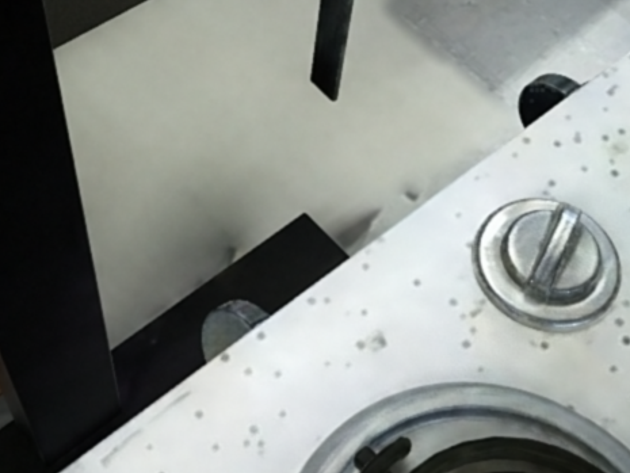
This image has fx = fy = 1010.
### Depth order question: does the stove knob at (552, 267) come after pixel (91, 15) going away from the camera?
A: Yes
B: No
B: No

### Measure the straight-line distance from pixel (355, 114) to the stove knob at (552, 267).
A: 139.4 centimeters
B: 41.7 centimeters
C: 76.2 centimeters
C: 76.2 centimeters

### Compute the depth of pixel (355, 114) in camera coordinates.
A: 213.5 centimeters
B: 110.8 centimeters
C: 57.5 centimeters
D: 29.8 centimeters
B: 110.8 centimeters

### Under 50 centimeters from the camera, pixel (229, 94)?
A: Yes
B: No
B: No

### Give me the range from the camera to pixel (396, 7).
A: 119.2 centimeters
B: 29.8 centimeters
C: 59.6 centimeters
A: 119.2 centimeters

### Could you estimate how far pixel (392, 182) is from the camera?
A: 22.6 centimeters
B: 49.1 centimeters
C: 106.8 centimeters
C: 106.8 centimeters

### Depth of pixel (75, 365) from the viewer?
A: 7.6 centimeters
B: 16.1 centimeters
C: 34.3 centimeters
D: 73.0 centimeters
D: 73.0 centimeters

